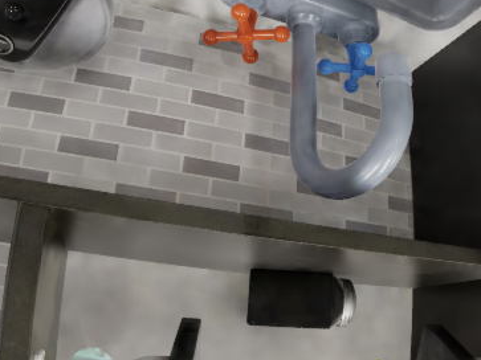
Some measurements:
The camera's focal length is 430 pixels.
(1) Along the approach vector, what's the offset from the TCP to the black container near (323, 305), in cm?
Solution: It's 8.1 cm.
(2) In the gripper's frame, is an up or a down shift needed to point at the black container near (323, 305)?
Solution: Move down.
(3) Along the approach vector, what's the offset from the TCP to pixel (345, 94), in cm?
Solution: It's 22.6 cm.
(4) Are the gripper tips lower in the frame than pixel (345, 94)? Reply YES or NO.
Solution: YES.
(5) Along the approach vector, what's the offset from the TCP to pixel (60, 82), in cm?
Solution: It's 13.8 cm.
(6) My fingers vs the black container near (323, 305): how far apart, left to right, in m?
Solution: 0.021 m to the right, roughly.
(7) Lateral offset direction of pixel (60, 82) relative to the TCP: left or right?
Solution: Left.
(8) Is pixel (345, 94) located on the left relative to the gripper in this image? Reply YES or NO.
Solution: NO.
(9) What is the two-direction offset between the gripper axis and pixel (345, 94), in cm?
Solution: You'd move 6.3 cm to the right and 12.1 cm up.
